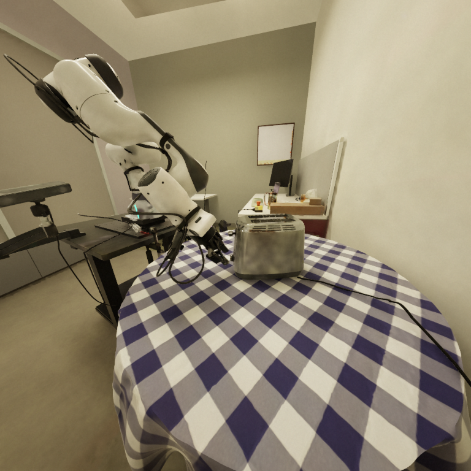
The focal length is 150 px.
need width of the silver toaster @ (267, 234)
Answer in a sentence.
Answer:
The breadth of the silver toaster @ (267, 234) is about 8.7 inches.
How far into the scene is the long carton @ (289, 210), counting from the camera? Answer in a sentence.
Answer:
The depth of the long carton @ (289, 210) is 52.9 inches.
How far is the toaster power cord @ (414, 320) from where the picture was taken? Answer in a sentence.
Answer:
As far as I can tell, the toaster power cord @ (414, 320) is 12.3 inches from the camera.
I want to know how far the silver toaster @ (267, 234) is from the long carton @ (289, 210). Answer in a sentence.
Answer:
The distance of the silver toaster @ (267, 234) from the long carton @ (289, 210) is about 39.0 inches.
what is distance of the silver toaster @ (267, 234) to the camera
Answer in a sentence.
Answer:
The range from the camera to the silver toaster @ (267, 234) is 17.9 inches.
